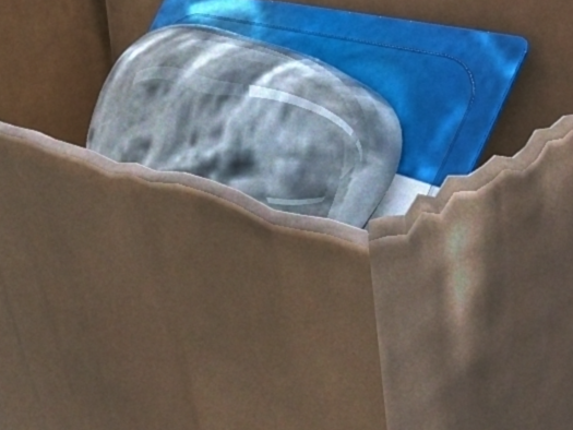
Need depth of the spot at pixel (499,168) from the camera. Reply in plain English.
The spot at pixel (499,168) has a depth from the camera of 134 mm.
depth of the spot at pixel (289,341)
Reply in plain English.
The z-distance from the camera to the spot at pixel (289,341) is 138 mm.
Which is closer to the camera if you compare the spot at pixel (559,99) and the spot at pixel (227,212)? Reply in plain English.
Between the spot at pixel (559,99) and the spot at pixel (227,212), the one more in the foreground is the spot at pixel (227,212).
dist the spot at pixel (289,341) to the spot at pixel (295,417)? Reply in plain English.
The spot at pixel (289,341) and the spot at pixel (295,417) are 12 mm apart.
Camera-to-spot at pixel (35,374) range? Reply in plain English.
The spot at pixel (35,374) lies at roughly 196 mm from the camera.
